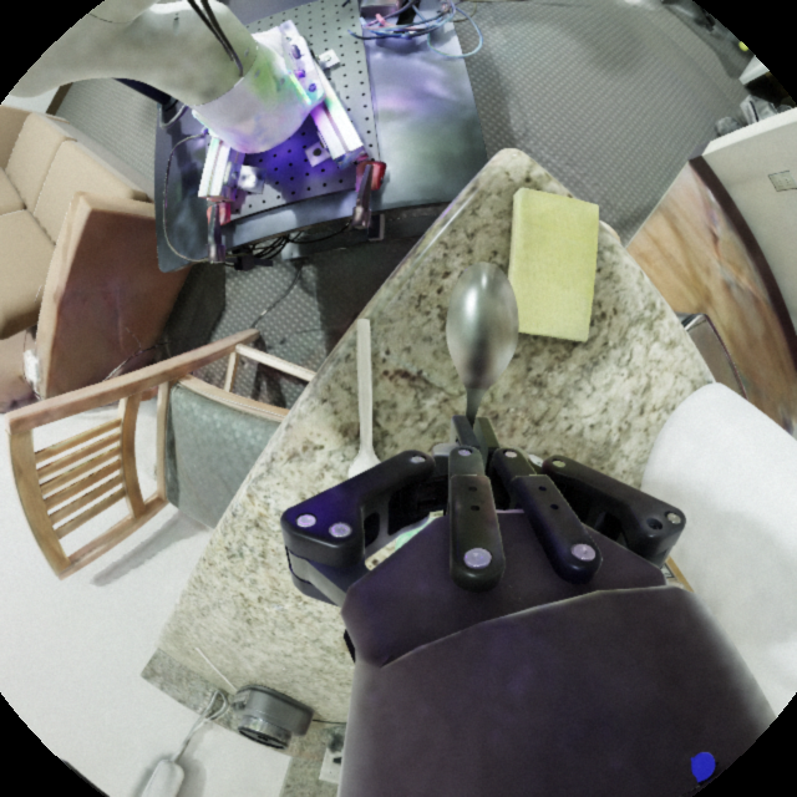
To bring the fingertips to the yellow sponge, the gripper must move 90 millimeters to the right, 87 millimeters up and 98 millimeters forward.
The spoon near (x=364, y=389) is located 141 millimeters from the end effector's fingertips.
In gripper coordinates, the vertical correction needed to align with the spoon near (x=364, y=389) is 15 millimeters down.
